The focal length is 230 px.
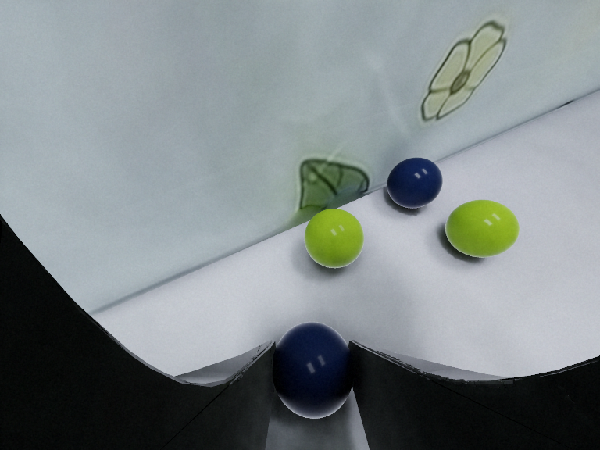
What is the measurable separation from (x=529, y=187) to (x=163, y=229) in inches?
9.97

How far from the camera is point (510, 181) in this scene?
0.180 metres

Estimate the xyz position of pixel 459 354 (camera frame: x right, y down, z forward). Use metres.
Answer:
(0.079, 0.064, 0.112)

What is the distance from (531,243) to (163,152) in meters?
0.214

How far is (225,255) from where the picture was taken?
14.4 centimetres

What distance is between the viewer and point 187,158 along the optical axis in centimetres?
8.8

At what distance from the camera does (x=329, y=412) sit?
0.081 meters

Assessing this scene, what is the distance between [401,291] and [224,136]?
12.1 cm

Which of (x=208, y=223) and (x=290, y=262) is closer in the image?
(x=208, y=223)

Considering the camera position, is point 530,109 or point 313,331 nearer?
point 313,331

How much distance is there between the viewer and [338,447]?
93 millimetres

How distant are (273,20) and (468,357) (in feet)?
0.534

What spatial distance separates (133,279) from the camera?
11.8cm

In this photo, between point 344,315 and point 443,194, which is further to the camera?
point 443,194

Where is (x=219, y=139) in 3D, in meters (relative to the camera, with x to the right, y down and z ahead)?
(-0.032, -0.034, 0.090)

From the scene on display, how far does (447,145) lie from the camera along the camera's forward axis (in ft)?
0.598

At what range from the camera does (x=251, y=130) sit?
9.4 cm

